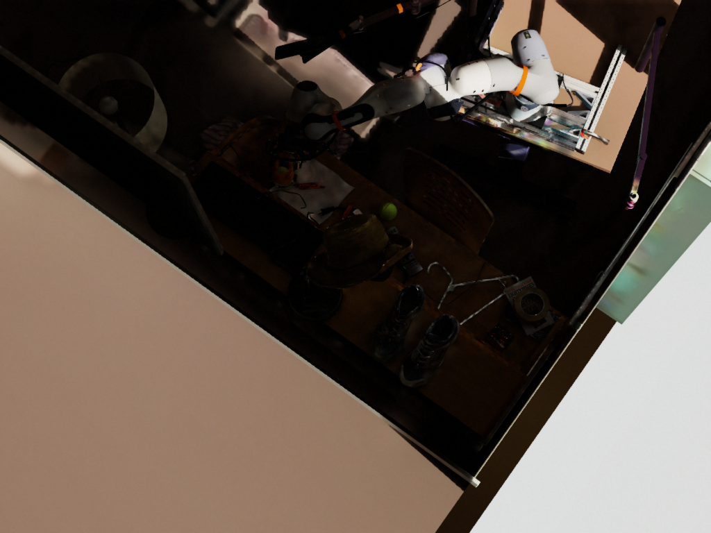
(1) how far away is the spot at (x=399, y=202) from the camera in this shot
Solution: Close to 14.4 ft.
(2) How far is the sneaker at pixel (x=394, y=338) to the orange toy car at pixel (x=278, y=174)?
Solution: I get 2.9 ft.
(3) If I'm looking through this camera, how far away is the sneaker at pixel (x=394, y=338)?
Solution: 12.4 ft.
